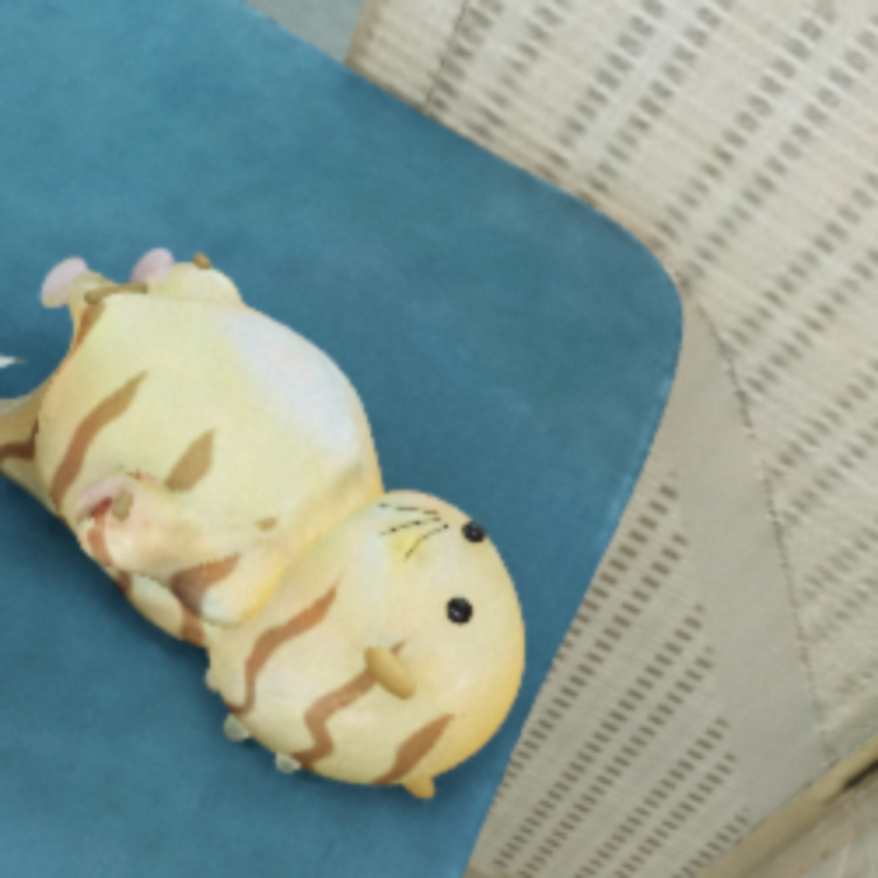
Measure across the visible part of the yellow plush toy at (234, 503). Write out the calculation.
Physical size ~ 19.3 cm
Opposite edges: (73, 340), (476, 748)
Size in pixels = sqrt((476 - 73)**2 + (748 - 340)**2) = 573 px
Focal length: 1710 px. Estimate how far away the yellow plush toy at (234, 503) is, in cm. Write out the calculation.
Depth = focal length * physical size / size in pixels = 1710 * 19.3 / 573 = 57.6 cm
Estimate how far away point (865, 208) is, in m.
0.82
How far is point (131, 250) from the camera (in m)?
0.72
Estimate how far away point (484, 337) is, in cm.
77.6
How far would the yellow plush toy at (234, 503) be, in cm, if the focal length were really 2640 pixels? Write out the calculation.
Depth = focal length * physical size / size in pixels = 2640 * 19.3 / 573 = 88.9 cm
